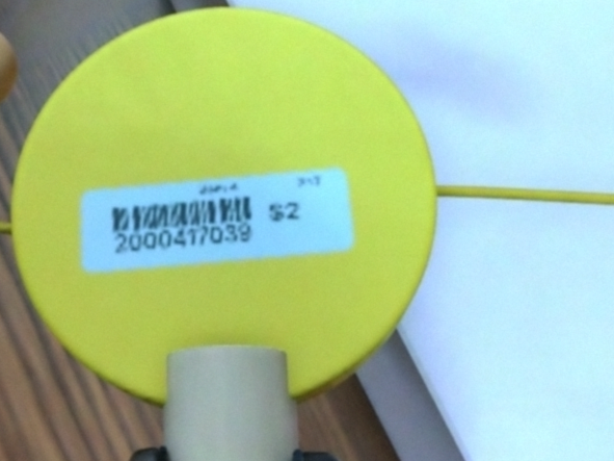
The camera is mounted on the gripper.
which one closer to camera, pixel <605, 100> or the yellow rattle drum @ <194, 215>?

The yellow rattle drum @ <194, 215>

How far is pixel <188, 344> from where the picture was taken (m)?

About 0.097 metres

how far away is pixel <101, 24> from pixel <561, 312>
Use m.

About 0.170 metres

Depth estimate for pixel <101, 24>, please. Use m.

About 0.259 metres

